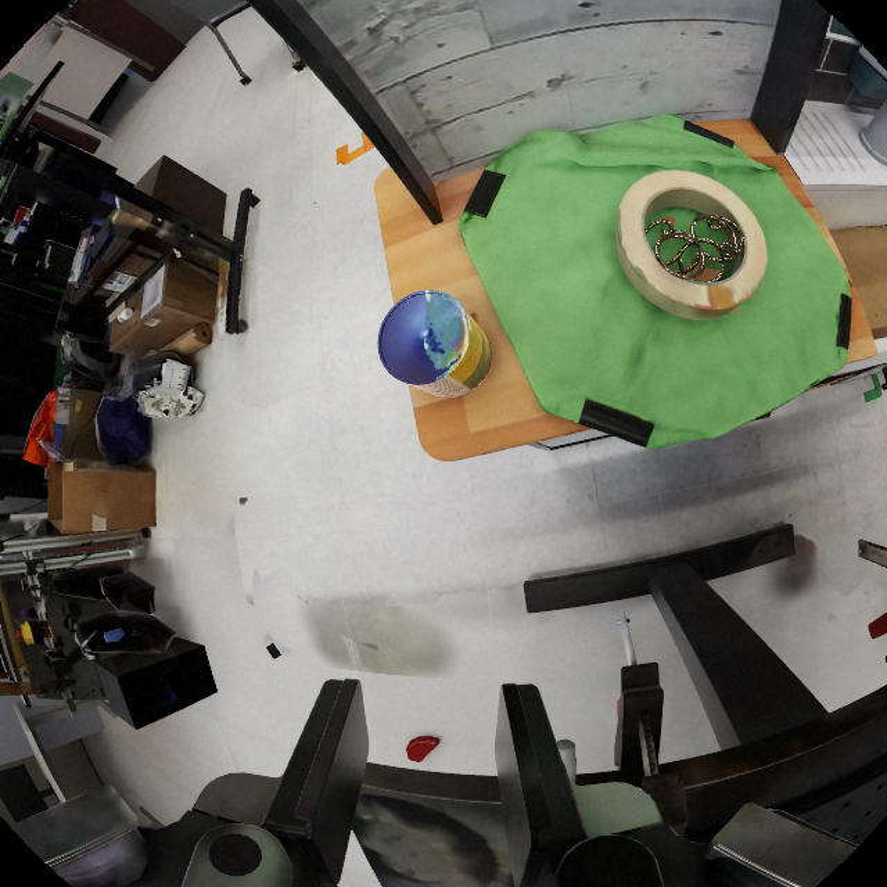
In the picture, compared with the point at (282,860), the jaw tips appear higher.
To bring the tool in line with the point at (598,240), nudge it right.
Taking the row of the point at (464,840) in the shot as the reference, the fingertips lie above it.
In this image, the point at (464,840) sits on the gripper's right.
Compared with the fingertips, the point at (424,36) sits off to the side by 1 cm to the left.
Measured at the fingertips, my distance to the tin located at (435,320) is 22 cm.
